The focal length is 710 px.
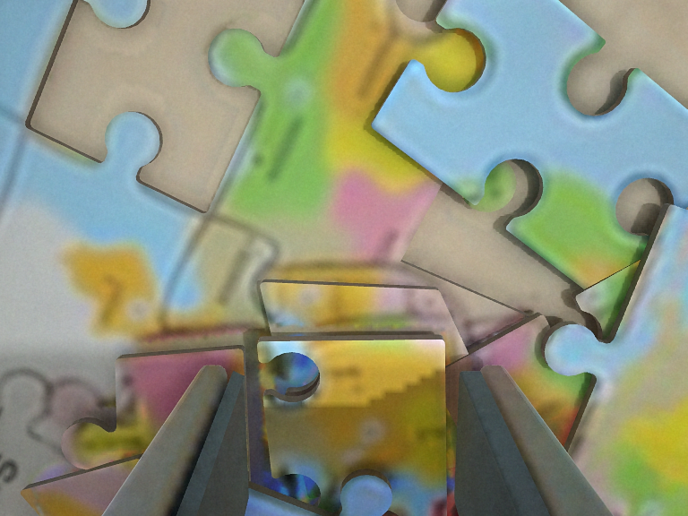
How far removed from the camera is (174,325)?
0.373 ft

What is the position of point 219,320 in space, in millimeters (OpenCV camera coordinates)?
(-20, 10, 113)

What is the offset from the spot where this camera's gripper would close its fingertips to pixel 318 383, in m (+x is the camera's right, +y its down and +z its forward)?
(-0.005, -0.008, 0.002)

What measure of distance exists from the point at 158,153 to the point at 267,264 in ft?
0.078

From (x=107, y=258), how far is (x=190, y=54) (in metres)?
0.034

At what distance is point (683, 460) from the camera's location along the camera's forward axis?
11.3 centimetres

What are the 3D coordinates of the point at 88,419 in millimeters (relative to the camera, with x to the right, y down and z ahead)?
(-42, 26, 116)

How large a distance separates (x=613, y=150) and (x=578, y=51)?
0.60 inches

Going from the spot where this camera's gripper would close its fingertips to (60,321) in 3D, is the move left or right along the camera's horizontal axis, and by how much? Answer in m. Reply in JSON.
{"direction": "left", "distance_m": 0.047}

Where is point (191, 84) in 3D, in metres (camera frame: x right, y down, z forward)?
(-0.023, -0.026, 0.107)

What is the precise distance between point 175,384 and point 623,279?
0.072 m

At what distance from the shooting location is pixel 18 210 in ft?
0.360

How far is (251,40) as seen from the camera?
10.3 centimetres

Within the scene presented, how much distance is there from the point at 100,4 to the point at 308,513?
84mm

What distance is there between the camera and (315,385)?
0.371ft

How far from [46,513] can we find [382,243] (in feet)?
0.238

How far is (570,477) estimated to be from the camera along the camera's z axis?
0.074 meters

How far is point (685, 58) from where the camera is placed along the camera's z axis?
0.105 meters

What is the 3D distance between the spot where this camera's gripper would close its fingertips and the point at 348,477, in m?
0.010

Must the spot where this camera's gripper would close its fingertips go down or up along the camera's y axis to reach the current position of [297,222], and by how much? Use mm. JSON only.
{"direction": "up", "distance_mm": 32}

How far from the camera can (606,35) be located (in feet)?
0.341

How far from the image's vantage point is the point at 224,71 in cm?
10.4
